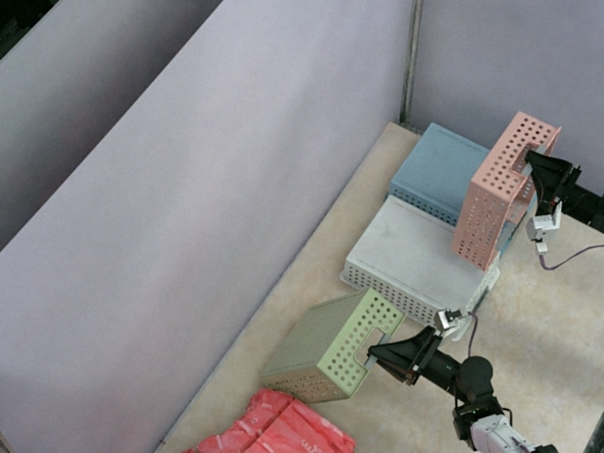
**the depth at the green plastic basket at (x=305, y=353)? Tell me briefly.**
It's 2.01 meters away.

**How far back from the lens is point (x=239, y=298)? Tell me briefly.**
It's 2.17 meters away.

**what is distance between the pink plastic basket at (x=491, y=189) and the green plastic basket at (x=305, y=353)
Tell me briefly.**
I get 0.46 meters.

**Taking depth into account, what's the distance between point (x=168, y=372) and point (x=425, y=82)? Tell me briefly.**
Roughly 0.92 meters.

